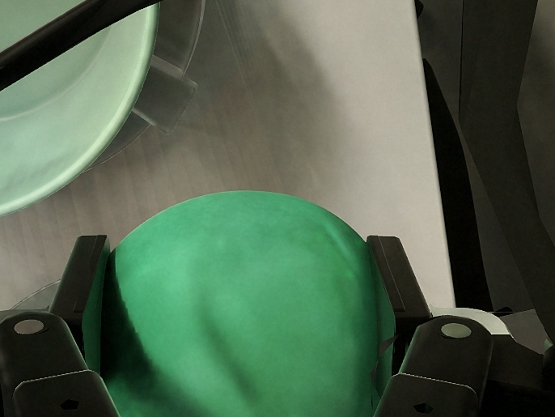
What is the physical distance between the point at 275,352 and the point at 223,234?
0.02 meters

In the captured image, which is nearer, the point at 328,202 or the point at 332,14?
the point at 332,14

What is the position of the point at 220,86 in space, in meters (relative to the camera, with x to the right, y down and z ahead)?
(-0.018, -0.038, 0.303)

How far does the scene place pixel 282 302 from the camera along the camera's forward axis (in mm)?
170

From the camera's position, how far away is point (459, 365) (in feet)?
0.46

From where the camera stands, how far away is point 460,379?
0.14 meters

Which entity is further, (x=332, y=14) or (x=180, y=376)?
(x=332, y=14)

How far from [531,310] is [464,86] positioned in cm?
58.2

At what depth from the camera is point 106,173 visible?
314mm

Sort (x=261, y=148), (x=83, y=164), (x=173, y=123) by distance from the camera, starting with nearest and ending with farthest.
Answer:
(x=83, y=164) < (x=173, y=123) < (x=261, y=148)

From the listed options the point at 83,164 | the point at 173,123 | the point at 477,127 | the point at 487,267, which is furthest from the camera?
the point at 487,267

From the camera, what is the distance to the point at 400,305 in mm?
163

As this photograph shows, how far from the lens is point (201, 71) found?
30.1 cm

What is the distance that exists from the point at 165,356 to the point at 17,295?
0.582ft

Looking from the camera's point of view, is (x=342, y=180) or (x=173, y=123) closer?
(x=173, y=123)

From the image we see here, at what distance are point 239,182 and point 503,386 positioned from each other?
0.583 feet

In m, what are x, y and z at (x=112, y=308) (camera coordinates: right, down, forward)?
(-0.030, 0.019, 0.177)

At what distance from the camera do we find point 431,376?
0.452ft

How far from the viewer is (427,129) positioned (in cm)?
30.7

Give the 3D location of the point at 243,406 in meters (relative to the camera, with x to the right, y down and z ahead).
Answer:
(-0.006, 0.035, 0.168)

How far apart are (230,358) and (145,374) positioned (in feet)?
0.05

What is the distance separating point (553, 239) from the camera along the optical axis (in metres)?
1.27

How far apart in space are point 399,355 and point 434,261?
165 millimetres
